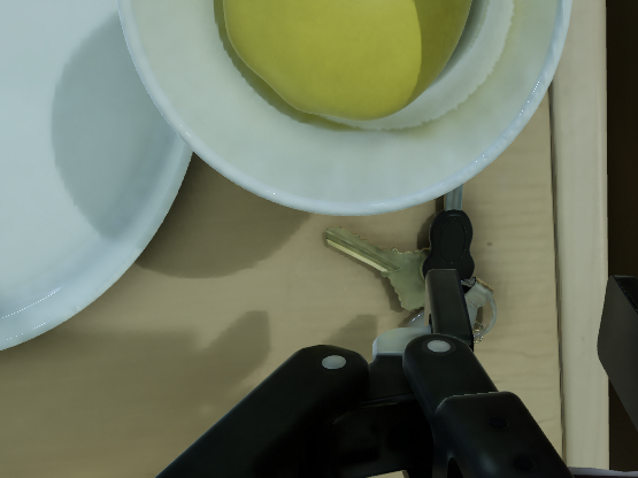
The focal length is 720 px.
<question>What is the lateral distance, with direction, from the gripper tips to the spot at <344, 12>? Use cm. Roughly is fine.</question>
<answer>Left by 4 cm.</answer>
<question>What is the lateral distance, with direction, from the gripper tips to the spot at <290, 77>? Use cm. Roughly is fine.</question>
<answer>Left by 6 cm.</answer>
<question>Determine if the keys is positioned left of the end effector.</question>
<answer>Yes.</answer>
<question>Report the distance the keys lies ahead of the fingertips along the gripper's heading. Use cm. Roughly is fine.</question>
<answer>9 cm.</answer>
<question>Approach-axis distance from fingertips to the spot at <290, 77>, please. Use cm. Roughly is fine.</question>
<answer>3 cm.</answer>
